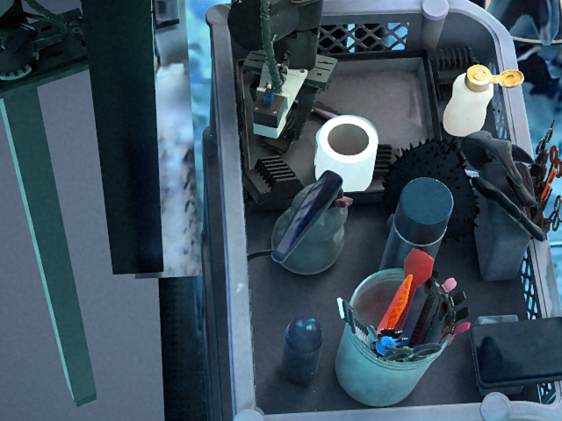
| the white powder bottle @ (474,99) / the spot at (358,127) distance | 0.14 m |
| the orange comb @ (401,303) / the black rectangular box @ (511,353) distance | 0.18 m |
| the spot at (390,382) / the spot at (496,12) distance | 1.25 m |
| the spot at (275,96) / the spot at (321,210) distance | 0.16 m |
| the spot at (364,254) / the spot at (414,123) distance | 0.19 m |
